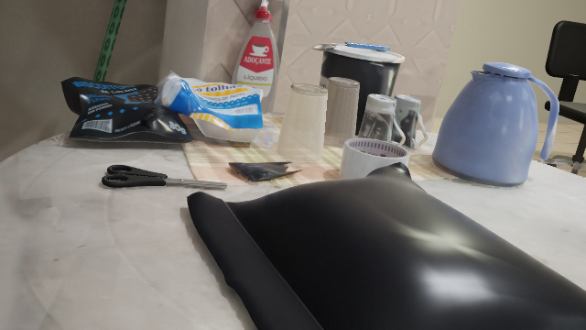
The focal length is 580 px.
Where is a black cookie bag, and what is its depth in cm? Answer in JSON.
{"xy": [103, 115], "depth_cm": 78.8}
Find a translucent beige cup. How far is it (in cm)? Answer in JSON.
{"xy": [296, 124], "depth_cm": 81.8}
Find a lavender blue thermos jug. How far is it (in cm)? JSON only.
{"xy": [480, 136], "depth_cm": 84.0}
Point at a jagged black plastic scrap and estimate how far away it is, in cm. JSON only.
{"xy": [269, 174], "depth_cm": 73.2}
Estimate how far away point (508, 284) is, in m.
0.442
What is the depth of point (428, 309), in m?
0.409
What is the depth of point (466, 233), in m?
0.495
